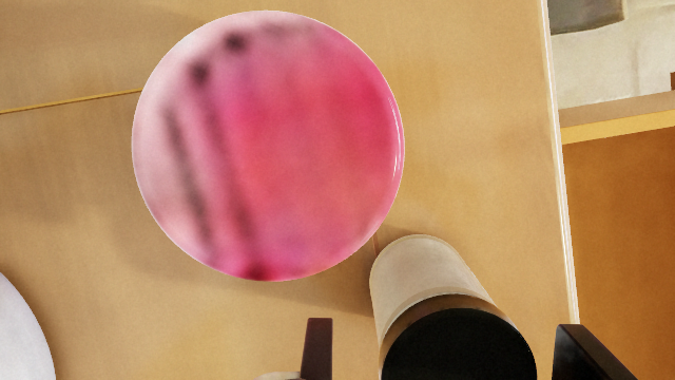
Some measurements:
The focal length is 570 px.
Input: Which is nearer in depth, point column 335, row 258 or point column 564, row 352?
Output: Point column 335, row 258.
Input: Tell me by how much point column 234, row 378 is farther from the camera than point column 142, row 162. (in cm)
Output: 15.1 centimeters.
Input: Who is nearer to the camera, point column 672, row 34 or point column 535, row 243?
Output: Closer: point column 535, row 243
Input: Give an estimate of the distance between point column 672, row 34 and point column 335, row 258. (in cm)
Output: Roughly 121.0 centimeters.
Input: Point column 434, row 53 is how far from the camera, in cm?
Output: I'd say 23.6 centimeters.
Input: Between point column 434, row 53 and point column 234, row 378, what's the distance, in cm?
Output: 16.9 centimeters
